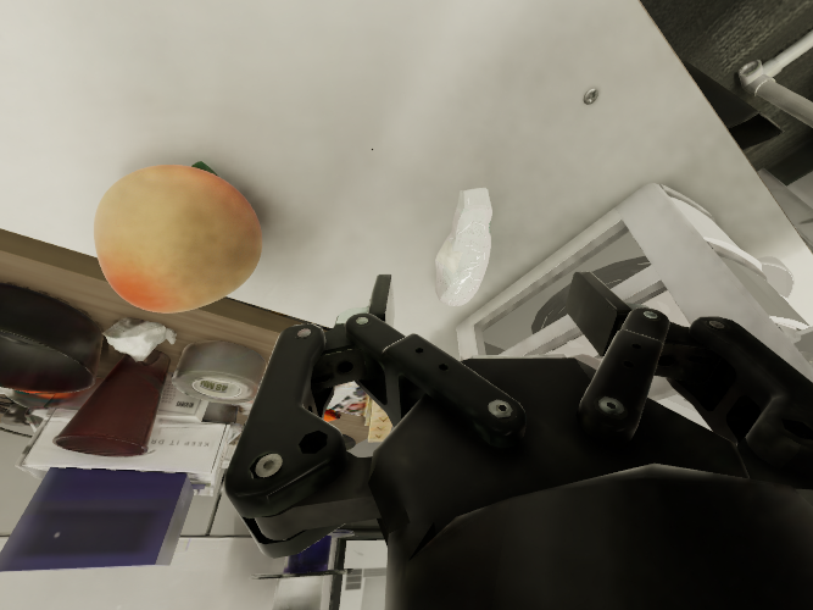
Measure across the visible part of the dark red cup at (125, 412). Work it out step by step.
Real size ≈ 8.6 cm
Opposite edges: (97, 388), (150, 433)
Size in pixels = √((150 − 97)² + (433 − 388)²) = 70 px
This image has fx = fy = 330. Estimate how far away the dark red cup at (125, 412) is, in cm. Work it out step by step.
Distance = focal length × real size / size in pixels = 330 × 8.6 / 70 = 40.5 cm
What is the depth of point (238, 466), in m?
0.067
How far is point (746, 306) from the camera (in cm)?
14.9
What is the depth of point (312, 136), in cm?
17.7
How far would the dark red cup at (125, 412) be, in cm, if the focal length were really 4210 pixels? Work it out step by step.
Distance = focal length × real size / size in pixels = 4210 × 8.6 / 70 = 517.2 cm
